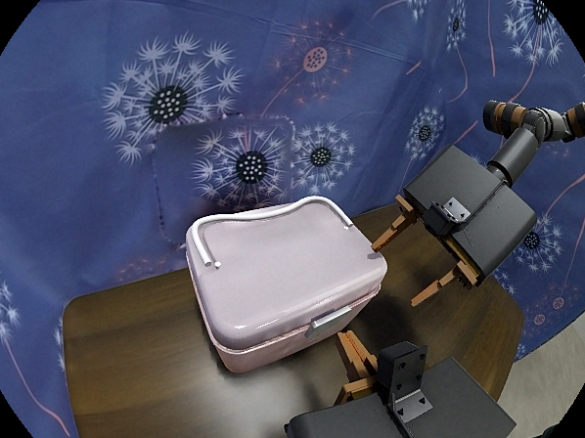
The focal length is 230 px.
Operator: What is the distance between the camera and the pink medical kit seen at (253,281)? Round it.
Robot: Measured from the camera, the pink medical kit seen at (253,281) is 21 cm away.
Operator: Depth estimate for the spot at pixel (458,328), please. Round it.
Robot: From where the picture was taken, the spot at pixel (458,328) is about 38 cm away.
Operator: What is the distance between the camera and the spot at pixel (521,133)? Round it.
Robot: Measured from the camera, the spot at pixel (521,133) is 17 cm away.
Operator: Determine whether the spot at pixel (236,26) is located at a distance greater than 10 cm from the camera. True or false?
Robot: true
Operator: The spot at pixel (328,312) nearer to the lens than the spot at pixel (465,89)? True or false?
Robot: true
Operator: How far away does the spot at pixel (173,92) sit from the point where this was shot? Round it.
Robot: The camera sees the spot at pixel (173,92) at a depth of 23 cm.
